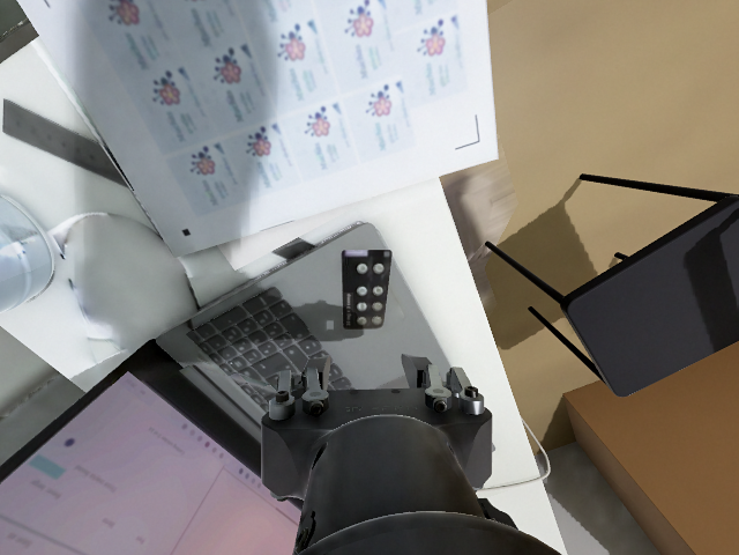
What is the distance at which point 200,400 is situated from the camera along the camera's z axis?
1.013 ft

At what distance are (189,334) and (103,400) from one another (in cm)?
7.9

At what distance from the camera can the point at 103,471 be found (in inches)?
9.11

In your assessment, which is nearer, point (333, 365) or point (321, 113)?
point (321, 113)

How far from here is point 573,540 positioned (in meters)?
1.327

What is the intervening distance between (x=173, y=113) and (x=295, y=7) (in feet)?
0.379

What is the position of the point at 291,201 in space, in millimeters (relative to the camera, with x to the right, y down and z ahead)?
(-67, -65, 245)

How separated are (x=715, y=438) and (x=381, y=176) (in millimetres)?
1683

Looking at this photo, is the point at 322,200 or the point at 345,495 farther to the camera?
the point at 322,200

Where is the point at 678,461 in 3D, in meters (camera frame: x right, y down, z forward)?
(1.157, 0.690, 1.069)

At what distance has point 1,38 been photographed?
0.194m

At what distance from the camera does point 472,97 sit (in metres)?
0.221

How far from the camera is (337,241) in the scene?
0.817 feet

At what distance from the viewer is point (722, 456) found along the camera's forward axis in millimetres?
1029

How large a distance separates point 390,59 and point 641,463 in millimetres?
1640

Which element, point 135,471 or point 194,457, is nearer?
point 135,471

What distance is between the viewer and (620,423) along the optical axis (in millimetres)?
1245

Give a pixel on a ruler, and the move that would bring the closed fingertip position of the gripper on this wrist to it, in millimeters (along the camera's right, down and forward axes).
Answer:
[92,152], offset (-215, -163, -7)
